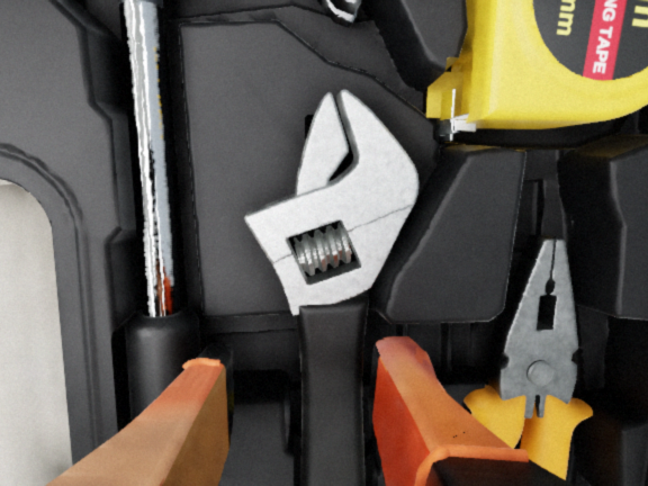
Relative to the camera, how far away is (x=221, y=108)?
0.117 m

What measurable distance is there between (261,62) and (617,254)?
0.109 meters

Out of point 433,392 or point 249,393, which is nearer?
point 433,392

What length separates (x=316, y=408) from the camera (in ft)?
0.411

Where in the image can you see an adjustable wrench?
(332, 262)

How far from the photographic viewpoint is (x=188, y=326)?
11.8 centimetres

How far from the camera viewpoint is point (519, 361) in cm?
13.1

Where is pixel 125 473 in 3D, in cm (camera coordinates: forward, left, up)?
(6.3, 2.8, -3.3)

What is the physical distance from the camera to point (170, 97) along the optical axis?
0.122 meters

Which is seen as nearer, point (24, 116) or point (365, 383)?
point (24, 116)

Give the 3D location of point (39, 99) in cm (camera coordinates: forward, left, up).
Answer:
(10.1, 6.5, 3.3)

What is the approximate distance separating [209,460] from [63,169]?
0.241 ft

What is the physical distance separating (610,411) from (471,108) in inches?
4.04

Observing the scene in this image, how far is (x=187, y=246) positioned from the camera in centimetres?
12.7

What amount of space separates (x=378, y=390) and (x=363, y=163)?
0.184ft

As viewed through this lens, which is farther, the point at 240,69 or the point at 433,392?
the point at 240,69

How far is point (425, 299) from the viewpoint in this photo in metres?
0.117

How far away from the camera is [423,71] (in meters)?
0.112
